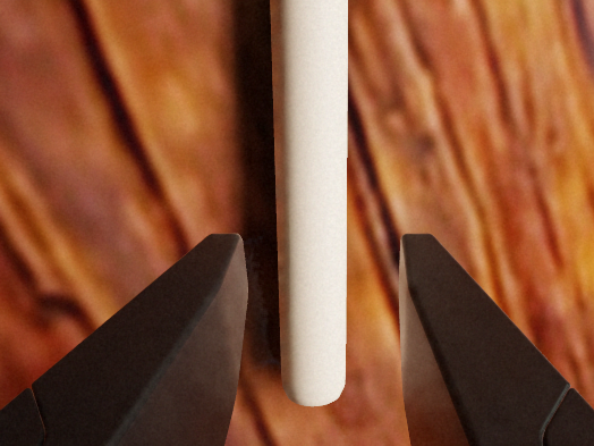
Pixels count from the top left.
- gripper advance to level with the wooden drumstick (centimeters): 4
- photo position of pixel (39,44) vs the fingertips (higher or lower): higher
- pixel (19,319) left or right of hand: left
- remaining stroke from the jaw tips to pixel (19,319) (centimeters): 3
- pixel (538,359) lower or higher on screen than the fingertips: lower
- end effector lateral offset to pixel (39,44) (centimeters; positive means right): -6
